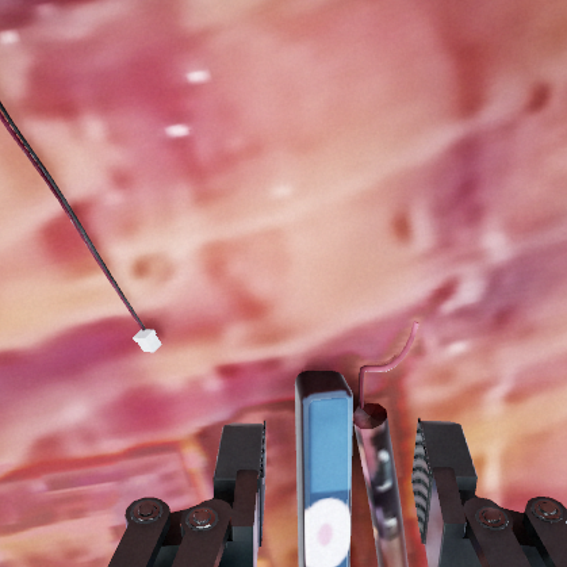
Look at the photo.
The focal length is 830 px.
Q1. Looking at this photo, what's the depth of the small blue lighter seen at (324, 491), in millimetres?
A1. About 202 mm.

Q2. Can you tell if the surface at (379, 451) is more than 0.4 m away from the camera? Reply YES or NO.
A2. NO

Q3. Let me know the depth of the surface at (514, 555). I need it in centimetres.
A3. I'd say 13.6 cm.

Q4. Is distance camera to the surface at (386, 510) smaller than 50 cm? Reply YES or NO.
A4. YES

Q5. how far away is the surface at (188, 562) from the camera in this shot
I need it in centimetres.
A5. Estimated at 13.6 cm.

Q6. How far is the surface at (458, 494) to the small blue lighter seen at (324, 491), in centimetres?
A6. Best guess: 5.9 cm.

